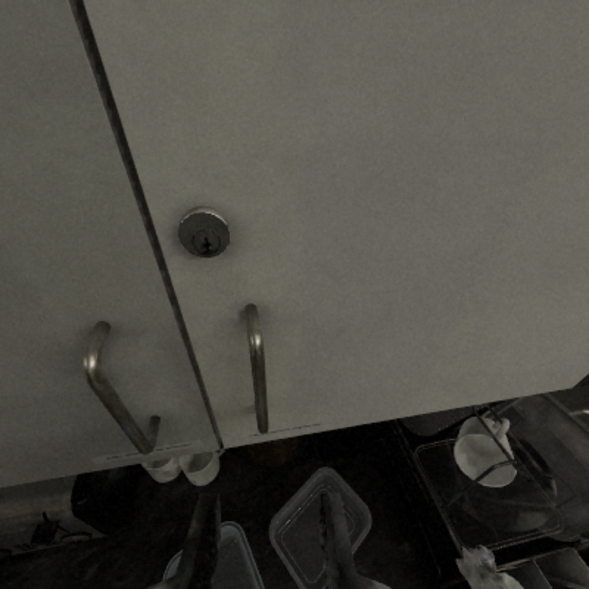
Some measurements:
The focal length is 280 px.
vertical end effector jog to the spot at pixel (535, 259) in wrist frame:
0.088 metres up
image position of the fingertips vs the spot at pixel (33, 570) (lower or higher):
Higher
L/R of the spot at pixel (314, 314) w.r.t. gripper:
Right
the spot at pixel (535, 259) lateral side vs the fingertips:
Right
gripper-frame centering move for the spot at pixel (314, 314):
0.025 metres right; 0.055 metres up
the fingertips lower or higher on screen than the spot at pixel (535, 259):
Lower
